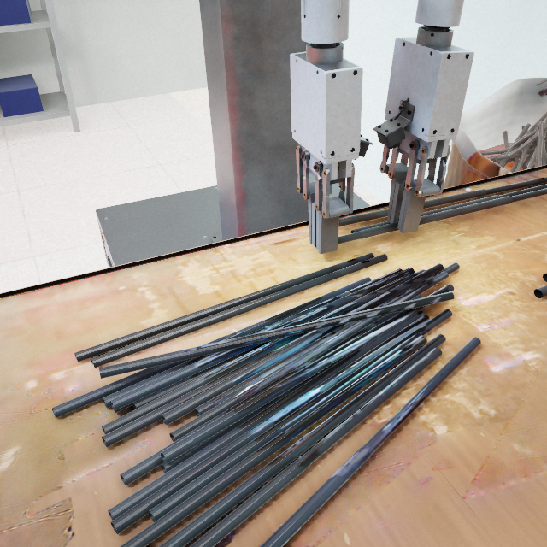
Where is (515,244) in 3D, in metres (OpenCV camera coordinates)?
(0.298, -0.035, 0.747)

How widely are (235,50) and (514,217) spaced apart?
0.468 m

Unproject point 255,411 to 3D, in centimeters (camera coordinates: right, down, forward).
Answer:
(-1.6, 11.7, 51.4)

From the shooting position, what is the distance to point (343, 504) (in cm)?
44.4

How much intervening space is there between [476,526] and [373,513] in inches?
2.81

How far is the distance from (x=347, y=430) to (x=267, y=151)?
61.3cm

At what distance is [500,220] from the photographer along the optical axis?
2.627ft

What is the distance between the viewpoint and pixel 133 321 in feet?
2.113

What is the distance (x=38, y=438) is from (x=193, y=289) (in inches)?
9.55

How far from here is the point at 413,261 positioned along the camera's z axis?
2.377 feet

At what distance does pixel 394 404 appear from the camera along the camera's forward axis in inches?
20.73

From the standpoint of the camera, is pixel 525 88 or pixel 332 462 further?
pixel 525 88

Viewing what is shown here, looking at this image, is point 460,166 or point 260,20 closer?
point 260,20

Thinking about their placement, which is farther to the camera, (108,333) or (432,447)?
(108,333)

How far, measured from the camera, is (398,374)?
1.800ft

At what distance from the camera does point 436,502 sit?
1.451 ft

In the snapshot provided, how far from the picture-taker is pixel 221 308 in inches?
25.51
